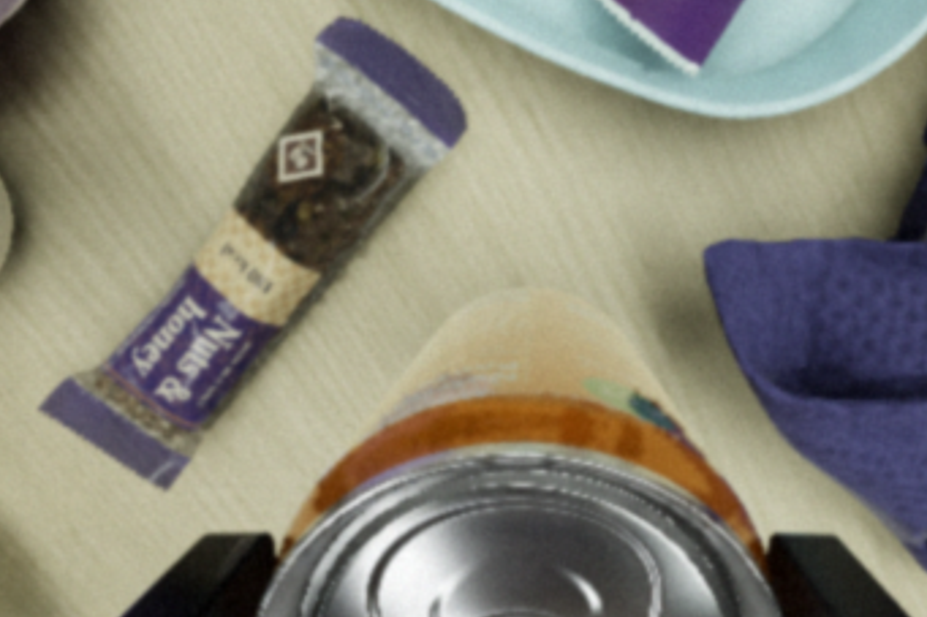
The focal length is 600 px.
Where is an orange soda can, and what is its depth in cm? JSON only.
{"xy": [485, 566], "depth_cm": 5.9}
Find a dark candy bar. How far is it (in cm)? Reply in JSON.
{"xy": [183, 349], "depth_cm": 18.1}
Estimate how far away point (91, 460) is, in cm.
21.3
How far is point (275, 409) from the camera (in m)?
0.209
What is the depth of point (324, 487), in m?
0.062
